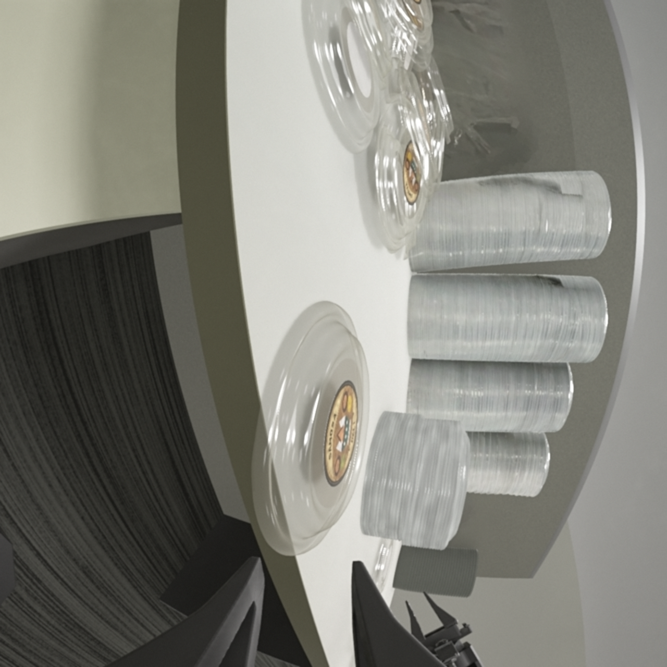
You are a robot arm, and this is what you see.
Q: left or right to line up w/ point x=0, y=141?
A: Left
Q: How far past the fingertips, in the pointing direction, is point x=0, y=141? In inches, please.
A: 1.3 inches
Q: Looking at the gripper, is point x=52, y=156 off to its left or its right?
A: Left
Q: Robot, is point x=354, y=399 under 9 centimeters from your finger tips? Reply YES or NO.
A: NO
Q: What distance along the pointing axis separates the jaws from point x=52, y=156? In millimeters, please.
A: 66 millimeters
